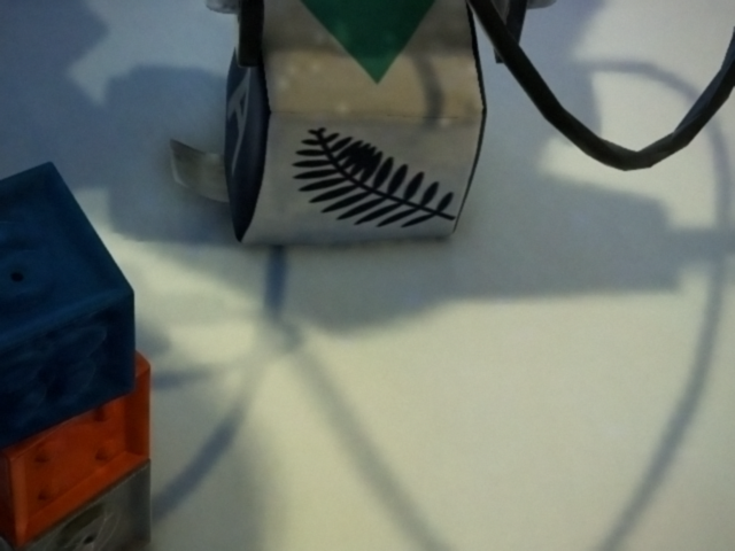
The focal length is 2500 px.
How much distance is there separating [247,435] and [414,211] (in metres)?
0.107

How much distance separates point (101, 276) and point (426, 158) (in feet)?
0.650

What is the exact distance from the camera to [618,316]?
3.028 feet

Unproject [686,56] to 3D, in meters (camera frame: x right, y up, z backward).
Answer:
(0.128, 0.088, -1.001)

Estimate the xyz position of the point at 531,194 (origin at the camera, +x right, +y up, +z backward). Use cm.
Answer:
(6.2, 3.1, -95.4)

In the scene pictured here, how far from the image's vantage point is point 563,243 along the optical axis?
941 millimetres

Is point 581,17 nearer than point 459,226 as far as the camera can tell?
No

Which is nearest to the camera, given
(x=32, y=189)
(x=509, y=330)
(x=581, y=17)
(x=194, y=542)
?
(x=32, y=189)

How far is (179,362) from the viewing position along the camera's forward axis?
0.896 meters

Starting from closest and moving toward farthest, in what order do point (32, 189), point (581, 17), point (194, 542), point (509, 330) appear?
point (32, 189) < point (194, 542) < point (509, 330) < point (581, 17)

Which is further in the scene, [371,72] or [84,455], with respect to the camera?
[371,72]

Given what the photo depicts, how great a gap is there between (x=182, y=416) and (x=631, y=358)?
16.6 centimetres

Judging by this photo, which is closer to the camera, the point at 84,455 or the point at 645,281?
the point at 84,455

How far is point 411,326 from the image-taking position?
2.995 ft

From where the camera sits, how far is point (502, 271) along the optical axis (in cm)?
93.1

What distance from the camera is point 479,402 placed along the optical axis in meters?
0.896

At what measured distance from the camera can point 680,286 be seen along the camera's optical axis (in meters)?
0.933

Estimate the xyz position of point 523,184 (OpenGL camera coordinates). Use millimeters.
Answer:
(60, 35, -956)

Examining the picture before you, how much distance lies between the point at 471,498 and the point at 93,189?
190mm

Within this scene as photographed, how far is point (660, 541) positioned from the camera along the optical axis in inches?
34.15

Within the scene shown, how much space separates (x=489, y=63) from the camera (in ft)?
3.251

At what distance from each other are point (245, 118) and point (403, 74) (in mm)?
68

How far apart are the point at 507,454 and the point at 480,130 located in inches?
4.52
